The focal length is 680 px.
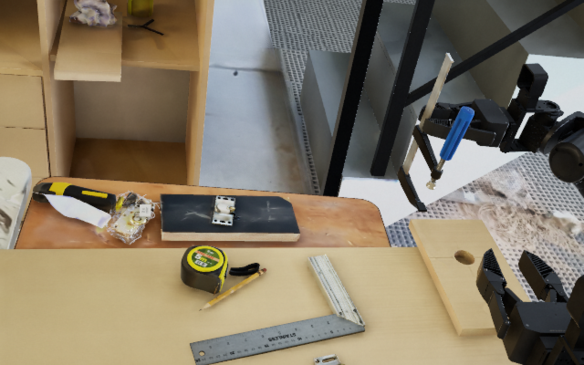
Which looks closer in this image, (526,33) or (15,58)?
(15,58)

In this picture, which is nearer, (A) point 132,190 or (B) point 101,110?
(A) point 132,190

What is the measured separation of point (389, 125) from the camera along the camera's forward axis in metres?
2.17

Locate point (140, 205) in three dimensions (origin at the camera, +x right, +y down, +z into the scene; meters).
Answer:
(-0.256, 0.039, 1.144)

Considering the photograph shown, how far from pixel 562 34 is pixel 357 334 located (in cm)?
160.5

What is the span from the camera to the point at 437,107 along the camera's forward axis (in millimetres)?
1248

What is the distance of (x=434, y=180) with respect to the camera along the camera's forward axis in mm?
1185

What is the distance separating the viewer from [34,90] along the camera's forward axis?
5.778 feet

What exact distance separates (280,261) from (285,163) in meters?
1.60

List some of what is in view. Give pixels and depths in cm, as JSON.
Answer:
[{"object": "black board", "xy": [181, 208], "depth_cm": 117.2}, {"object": "yellow tape measure", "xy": [198, 264], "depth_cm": 101.1}, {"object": "yellow pencil", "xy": [228, 291], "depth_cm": 102.6}, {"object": "steel try square", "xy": [280, 340], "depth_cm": 96.8}, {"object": "clamp", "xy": [428, 152], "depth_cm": 120.2}]

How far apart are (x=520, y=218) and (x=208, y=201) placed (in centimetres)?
188.2

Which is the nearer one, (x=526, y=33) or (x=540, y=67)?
(x=540, y=67)

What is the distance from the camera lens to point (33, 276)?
1.00 m

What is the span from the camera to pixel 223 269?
1.01m

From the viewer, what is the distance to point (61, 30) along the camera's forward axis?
180.4 cm

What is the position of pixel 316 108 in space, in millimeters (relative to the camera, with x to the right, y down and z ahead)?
(98, -300, 2745)

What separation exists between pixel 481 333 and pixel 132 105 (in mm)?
1626

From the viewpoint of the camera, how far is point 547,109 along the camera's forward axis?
1.24m
